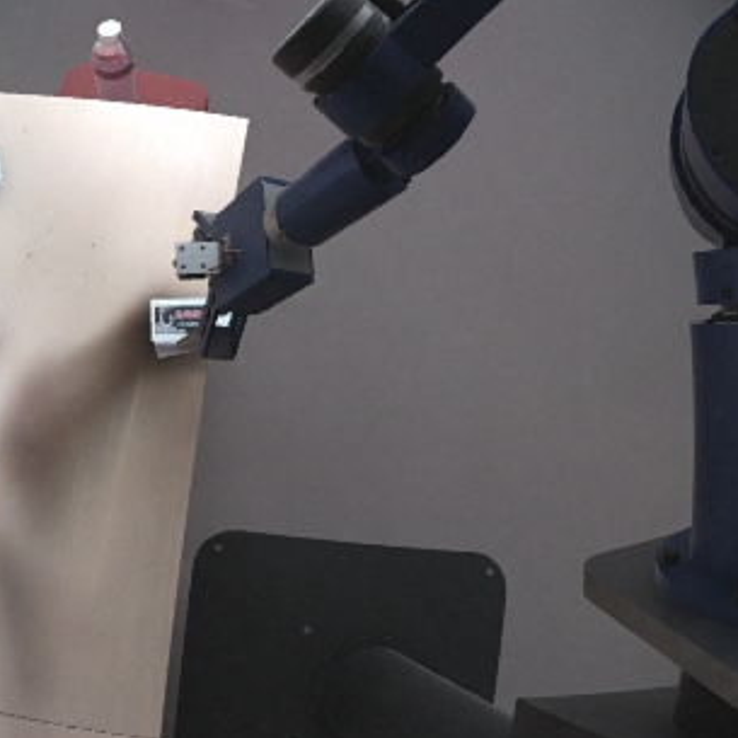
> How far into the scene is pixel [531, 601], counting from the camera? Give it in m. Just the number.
1.45
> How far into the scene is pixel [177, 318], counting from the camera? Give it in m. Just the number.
0.64
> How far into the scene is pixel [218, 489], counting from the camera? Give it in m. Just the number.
1.34
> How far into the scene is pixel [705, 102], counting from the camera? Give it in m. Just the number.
0.19
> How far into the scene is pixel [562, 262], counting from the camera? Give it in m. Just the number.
1.71
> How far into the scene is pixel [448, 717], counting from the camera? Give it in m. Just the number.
0.58
